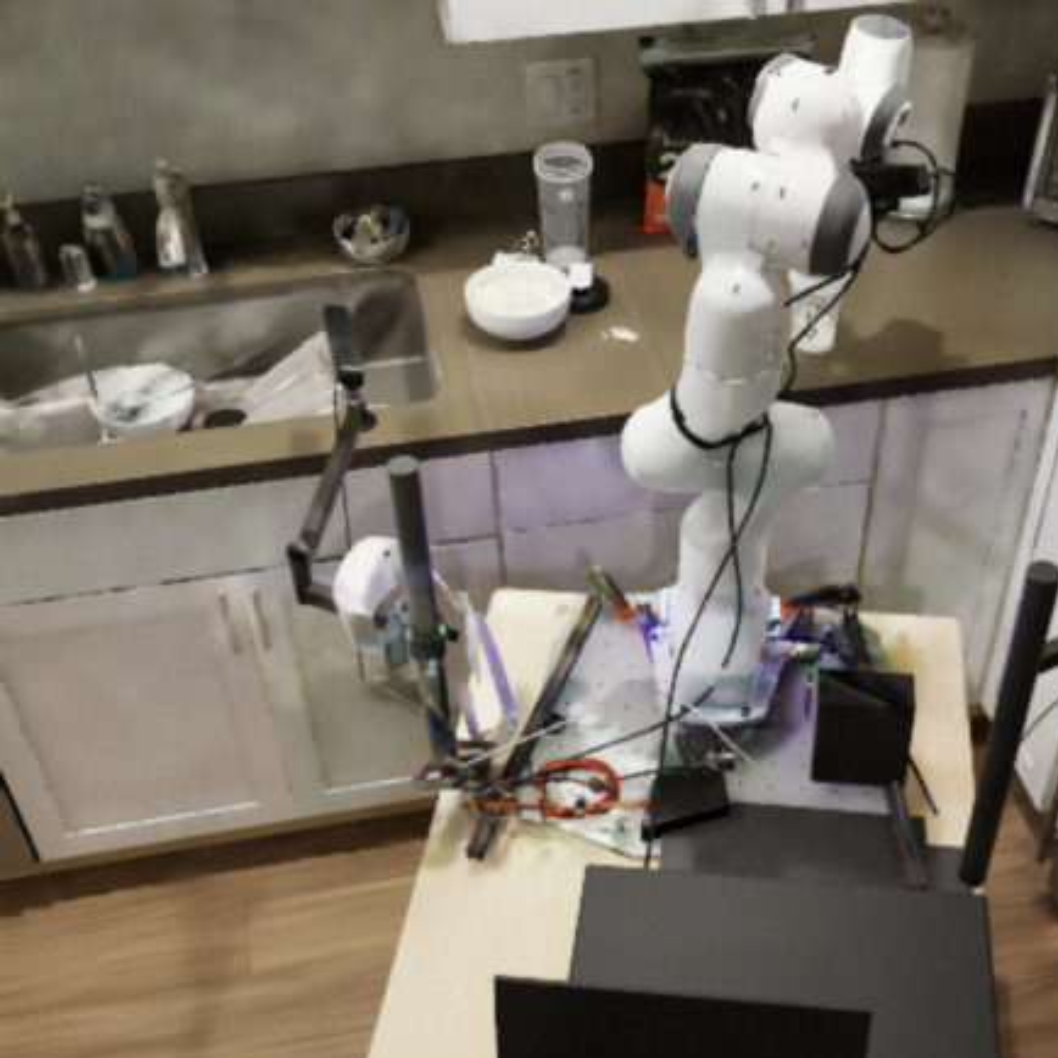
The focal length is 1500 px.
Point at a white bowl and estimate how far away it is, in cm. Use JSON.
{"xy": [537, 320], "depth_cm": 229.7}
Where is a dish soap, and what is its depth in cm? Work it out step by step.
Position in the image: (101, 230)
Opposite edges: (86, 183), (118, 279)
Apparent size = √((118 - 86)² + (279 - 183)²) = 101 px
Physical size ≈ 16.0 cm
Distance = focal length · physical size / apparent size = 1500 · 16.0 / 101 = 237.6 cm
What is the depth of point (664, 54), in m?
2.407
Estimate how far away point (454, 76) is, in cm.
248.2
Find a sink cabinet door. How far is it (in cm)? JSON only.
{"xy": [140, 722], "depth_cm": 246.7}
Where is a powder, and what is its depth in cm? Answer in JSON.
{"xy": [488, 298], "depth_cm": 232.0}
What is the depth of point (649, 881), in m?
1.719
